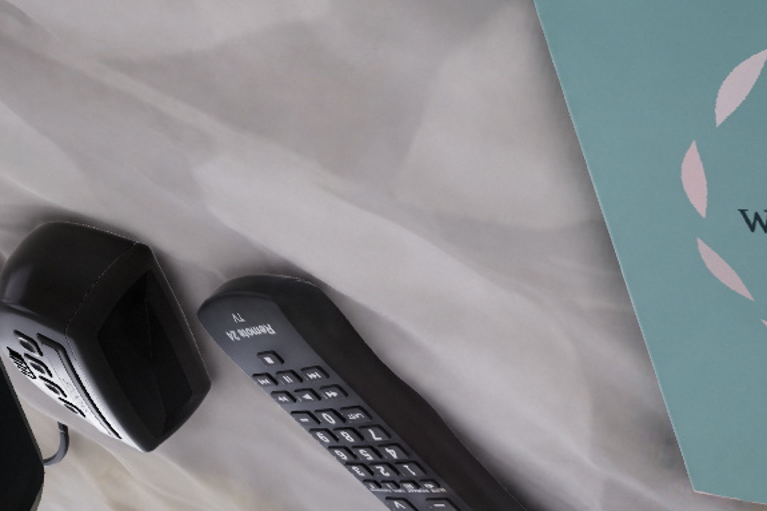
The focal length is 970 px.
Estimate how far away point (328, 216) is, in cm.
27.8
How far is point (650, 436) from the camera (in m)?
0.311
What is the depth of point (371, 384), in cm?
33.2
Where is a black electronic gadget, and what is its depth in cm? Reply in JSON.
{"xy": [76, 300], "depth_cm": 33.0}
